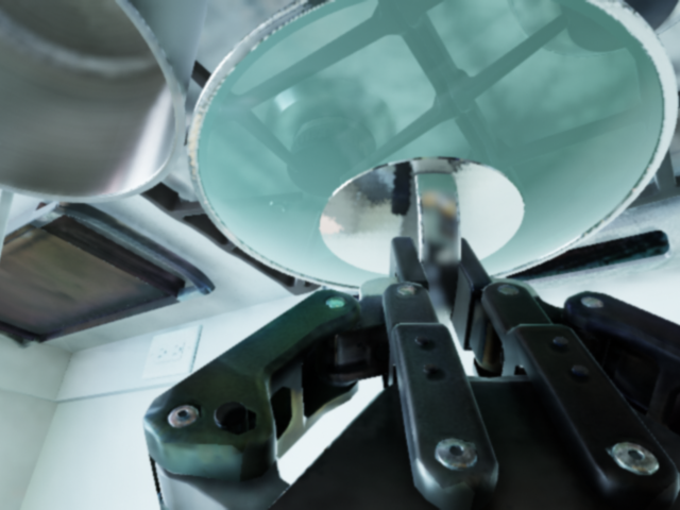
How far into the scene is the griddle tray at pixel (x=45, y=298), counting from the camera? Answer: ~708 millimetres
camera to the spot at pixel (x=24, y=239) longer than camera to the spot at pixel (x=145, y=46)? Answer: yes
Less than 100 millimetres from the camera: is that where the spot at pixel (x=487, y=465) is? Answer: yes
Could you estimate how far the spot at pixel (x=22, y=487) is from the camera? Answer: ~883 millimetres
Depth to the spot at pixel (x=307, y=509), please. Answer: ~69 millimetres
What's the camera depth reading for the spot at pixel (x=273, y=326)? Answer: ~109 millimetres
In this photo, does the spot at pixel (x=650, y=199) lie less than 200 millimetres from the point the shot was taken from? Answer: no
